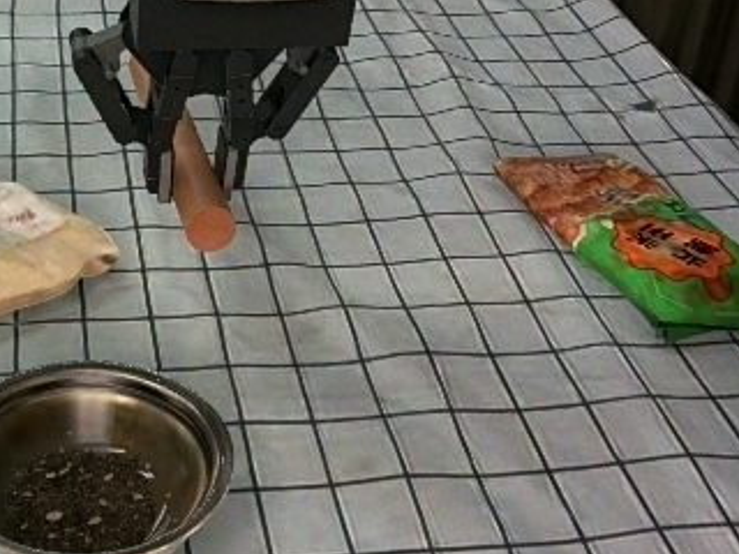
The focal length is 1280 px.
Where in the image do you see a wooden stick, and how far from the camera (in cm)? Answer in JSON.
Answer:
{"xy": [211, 231], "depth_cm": 63.7}

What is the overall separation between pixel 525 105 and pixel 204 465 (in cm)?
50.4

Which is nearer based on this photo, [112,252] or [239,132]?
[239,132]

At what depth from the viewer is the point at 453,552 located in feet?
1.994

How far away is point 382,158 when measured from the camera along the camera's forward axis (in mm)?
911

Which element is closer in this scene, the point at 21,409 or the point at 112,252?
the point at 21,409

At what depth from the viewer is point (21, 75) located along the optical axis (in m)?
0.955

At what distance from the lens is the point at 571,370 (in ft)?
2.403

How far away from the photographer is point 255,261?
0.783 metres

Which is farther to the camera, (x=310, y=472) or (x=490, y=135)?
(x=490, y=135)

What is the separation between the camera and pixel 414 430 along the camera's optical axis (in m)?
0.673

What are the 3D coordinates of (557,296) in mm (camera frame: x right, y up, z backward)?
(113, -12, -789)

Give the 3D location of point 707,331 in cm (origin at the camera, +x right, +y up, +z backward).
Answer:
(19.6, -3.2, -76.7)

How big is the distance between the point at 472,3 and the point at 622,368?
1.709 feet

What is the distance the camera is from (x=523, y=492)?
0.649 metres

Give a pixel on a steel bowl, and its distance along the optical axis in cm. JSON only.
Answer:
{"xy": [190, 460], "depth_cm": 60.0}

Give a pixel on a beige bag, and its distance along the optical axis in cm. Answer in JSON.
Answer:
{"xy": [3, 266], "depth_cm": 70.4}

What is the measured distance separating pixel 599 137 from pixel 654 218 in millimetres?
149

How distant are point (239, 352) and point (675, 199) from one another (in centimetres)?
32.9

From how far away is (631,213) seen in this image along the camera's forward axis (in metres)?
0.843
